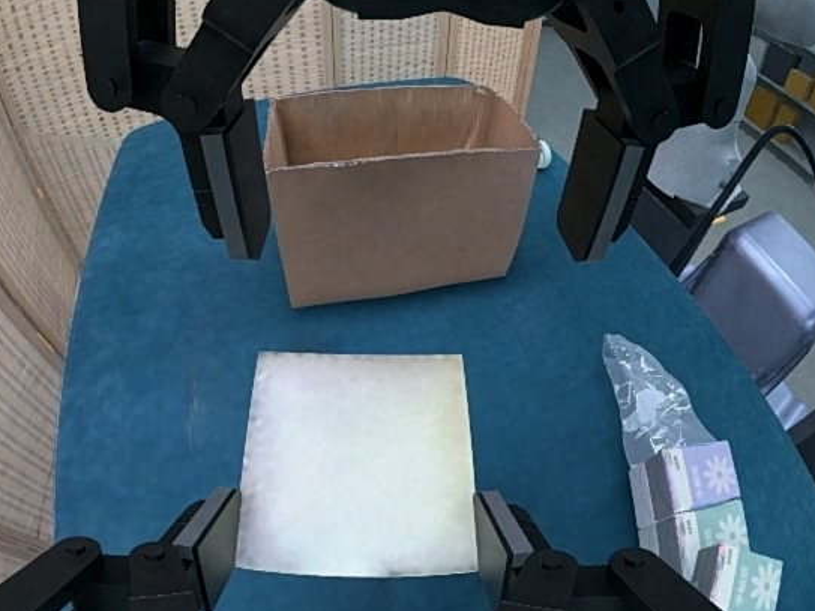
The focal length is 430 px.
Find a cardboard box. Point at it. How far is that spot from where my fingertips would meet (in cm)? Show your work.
Where the fingertips would meet: at (356, 520), depth ≈ 11.3 cm
Cardboard box: at (402, 230), depth ≈ 36.2 cm
Forward = object depth - fingertip depth = 36.2 - 11.3 = 24.9 cm
Right of the fingertips ≈ 3.0 cm
Down from the fingertips ≈ -10.3 cm
Total distance = sqrt(forward^2 + right^2 + down^2) = sqrt(24.9^2 + 3.0^2 + (-10.3)^2) = 27.1 cm
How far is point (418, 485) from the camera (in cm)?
11.7
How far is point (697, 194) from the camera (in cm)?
49.6
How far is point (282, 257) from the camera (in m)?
0.357
